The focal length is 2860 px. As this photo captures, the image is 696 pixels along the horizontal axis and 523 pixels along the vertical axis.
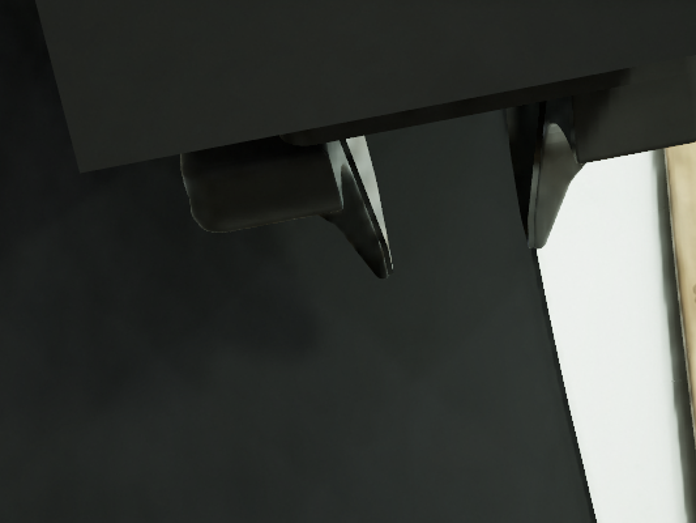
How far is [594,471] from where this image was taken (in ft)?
1.976

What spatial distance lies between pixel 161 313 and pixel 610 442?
10.3cm

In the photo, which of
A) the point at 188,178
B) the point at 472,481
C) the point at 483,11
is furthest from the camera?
the point at 472,481

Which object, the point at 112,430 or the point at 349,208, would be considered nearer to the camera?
the point at 349,208

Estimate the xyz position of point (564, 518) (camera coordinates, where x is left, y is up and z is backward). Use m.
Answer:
(-0.045, -0.054, -0.600)

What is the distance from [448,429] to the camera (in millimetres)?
611

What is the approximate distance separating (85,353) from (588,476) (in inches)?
4.44

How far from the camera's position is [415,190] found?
2.095 feet

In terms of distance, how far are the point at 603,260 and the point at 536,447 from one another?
0.046 meters

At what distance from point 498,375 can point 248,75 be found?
29.1 centimetres

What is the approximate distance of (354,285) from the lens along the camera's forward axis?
2.061ft

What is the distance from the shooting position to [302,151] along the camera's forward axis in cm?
39.4

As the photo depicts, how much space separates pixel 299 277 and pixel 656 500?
0.307 feet

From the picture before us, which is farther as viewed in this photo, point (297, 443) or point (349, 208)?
point (297, 443)

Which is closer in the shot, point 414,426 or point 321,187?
point 321,187

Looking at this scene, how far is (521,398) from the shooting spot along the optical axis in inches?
24.15

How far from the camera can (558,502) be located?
60.2 cm

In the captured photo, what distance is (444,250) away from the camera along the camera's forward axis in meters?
0.631

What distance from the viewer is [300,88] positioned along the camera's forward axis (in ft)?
1.095

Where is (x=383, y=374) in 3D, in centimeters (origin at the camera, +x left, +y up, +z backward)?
(-0.8, -2.4, -61.8)

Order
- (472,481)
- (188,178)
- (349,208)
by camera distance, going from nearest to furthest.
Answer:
1. (188,178)
2. (349,208)
3. (472,481)

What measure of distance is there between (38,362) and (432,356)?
0.282 feet

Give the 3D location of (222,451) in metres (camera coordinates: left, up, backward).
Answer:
(0.027, -0.041, -0.611)
